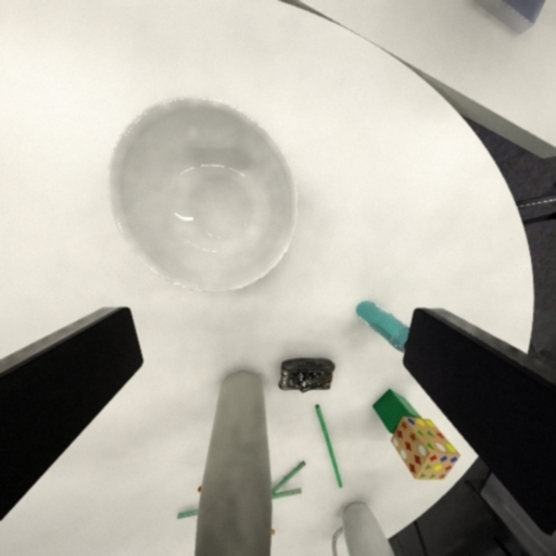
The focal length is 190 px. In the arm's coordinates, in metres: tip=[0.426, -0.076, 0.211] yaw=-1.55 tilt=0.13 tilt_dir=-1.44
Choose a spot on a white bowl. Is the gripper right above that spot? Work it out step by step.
White bowl: pixel (241, 188)
Spot straight below the gripper: (258, 250)
Offset right in the picture ≈ -0.016 m
Offset up in the picture ≈ 0.069 m
Picture right, in the arm's axes = (cos(yaw), sin(yaw)) = (cos(-1.55), sin(-1.55)) = (0.021, -1.000)
Picture up, in the arm's axes = (-sin(yaw), cos(yaw)) = (1.000, 0.021)
Move = offset right × picture right + offset up × picture up = -0.016 × (0.021, -1.000) + 0.069 × (1.000, 0.021) = (0.069, 0.017) m
Goal = tip + move = (0.426, -0.076) + (0.069, 0.017) = (0.495, -0.059) m
Distance to move = √(0.069² + 0.017²) = 0.071 m
Lined up (within 0.02 m)? 0.071 ≥ 0.02, so no
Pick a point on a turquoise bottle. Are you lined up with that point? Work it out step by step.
Turquoise bottle: pixel (369, 315)
Spot straight below the gripper: (258, 250)
Offset right in the picture ≈ 0.153 m
Offset up in the picture ≈ -0.095 m
Picture right, in the arm's axes = (cos(yaw), sin(yaw)) = (cos(-1.55), sin(-1.55)) = (0.021, -1.000)
Picture up, in the arm's axes = (-sin(yaw), cos(yaw)) = (1.000, 0.021)
Move = offset right × picture right + offset up × picture up = 0.153 × (0.021, -1.000) + (-0.095) × (1.000, 0.021) = (-0.092, -0.155) m
Goal = tip + move = (0.426, -0.076) + (-0.092, -0.155) = (0.334, -0.231) m
Distance to move = √((-0.092)² + (-0.155)²) = 0.180 m
Lined up (within 0.02 m)? 0.180 ≥ 0.02, so no
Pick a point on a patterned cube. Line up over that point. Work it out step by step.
Patterned cube: pixel (432, 455)
Spot straight below the gripper: (258, 250)
Offset right in the picture ≈ 0.231 m
Offset up in the picture ≈ -0.282 m
Picture right, in the arm's axes = (cos(yaw), sin(yaw)) = (cos(-1.55), sin(-1.55)) = (0.021, -1.000)
Picture up, in the arm's axes = (-sin(yaw), cos(yaw)) = (1.000, 0.021)
Move = offset right × picture right + offset up × picture up = 0.231 × (0.021, -1.000) + (-0.282) × (1.000, 0.021) = (-0.277, -0.237) m
Goal = tip + move = (0.426, -0.076) + (-0.277, -0.237) = (0.149, -0.313) m
Distance to move = √((-0.277)² + (-0.237)²) = 0.365 m
Lined up already (within 0.02 m)? 0.365 ≥ 0.02, so no
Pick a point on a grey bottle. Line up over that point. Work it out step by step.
Grey bottle: pixel (235, 504)
Spot straight below the gripper: (258, 250)
Offset right in the picture ≈ -0.030 m
Offset up in the picture ≈ -0.192 m
Picture right, in the arm's axes = (cos(yaw), sin(yaw)) = (cos(-1.55), sin(-1.55)) = (0.021, -1.000)
Picture up, in the arm's axes = (-sin(yaw), cos(yaw)) = (1.000, 0.021)
Move = offset right × picture right + offset up × picture up = -0.030 × (0.021, -1.000) + (-0.192) × (1.000, 0.021) = (-0.193, 0.026) m
Goal = tip + move = (0.426, -0.076) + (-0.193, 0.026) = (0.233, -0.050) m
Distance to move = √((-0.193)² + 0.026²) = 0.195 m
Lined up already (within 0.02 m)? 0.195 ≥ 0.02, so no
